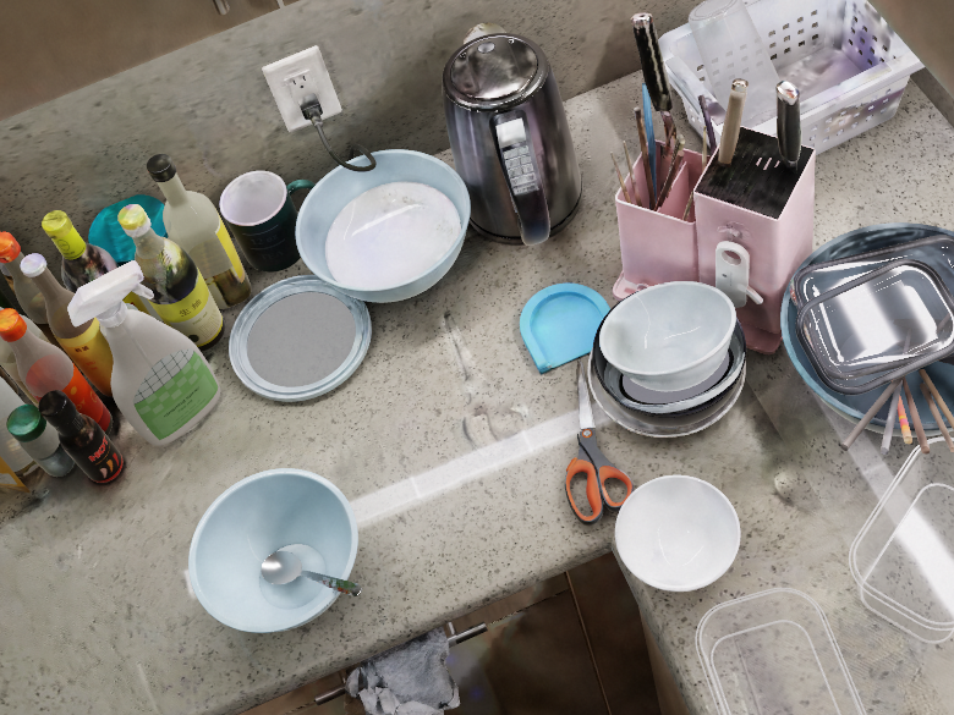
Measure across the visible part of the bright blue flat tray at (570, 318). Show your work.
Physical span ~ 11.1 cm
Edge pixels: (523, 342), (605, 301)
Span in pixels = sqrt((605 - 523)**2 + (342 - 301)**2) = 92 px
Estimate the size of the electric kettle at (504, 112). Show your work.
Physical span ~ 27.2 cm
Edge pixels: (483, 23), (535, 244)
Span in pixels = sqrt((535 - 483)**2 + (244 - 23)**2) = 227 px
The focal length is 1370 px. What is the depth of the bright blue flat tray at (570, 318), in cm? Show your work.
Distance = focal length * physical span / span in pixels = 1370 * 11.1 / 92 = 165.3 cm
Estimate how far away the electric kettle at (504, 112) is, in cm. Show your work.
Distance = focal length * physical span / span in pixels = 1370 * 27.2 / 227 = 164.2 cm
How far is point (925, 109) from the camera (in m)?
1.738
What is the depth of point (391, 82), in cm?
171.1
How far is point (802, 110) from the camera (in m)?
1.600
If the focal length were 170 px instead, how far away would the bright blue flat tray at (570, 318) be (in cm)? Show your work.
Distance = focal length * physical span / span in pixels = 170 * 11.1 / 92 = 20.5 cm
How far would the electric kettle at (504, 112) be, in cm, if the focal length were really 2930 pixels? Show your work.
Distance = focal length * physical span / span in pixels = 2930 * 27.2 / 227 = 351.1 cm
